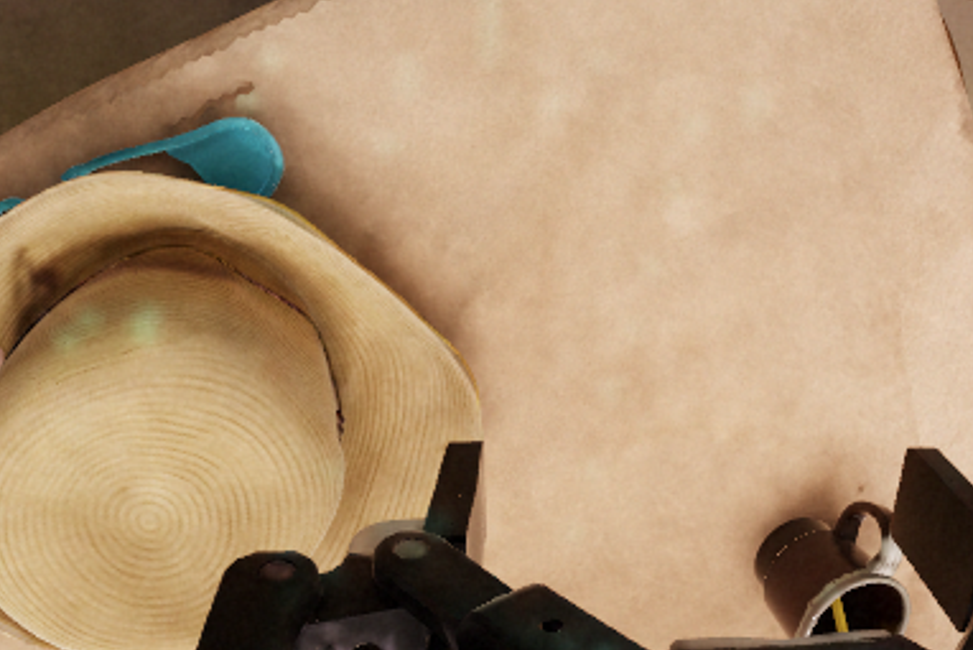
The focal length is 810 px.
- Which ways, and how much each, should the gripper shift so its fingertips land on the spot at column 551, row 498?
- Left 2.9 cm, down 14.7 cm, forward 26.2 cm.
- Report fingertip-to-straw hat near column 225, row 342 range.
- About 20.2 cm.
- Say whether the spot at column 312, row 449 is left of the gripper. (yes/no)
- Yes.
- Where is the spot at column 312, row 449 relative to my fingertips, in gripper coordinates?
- Left 12.6 cm, down 5.6 cm, forward 13.7 cm.
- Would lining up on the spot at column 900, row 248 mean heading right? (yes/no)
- Yes.
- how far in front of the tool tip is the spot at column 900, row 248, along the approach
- About 29.3 cm.
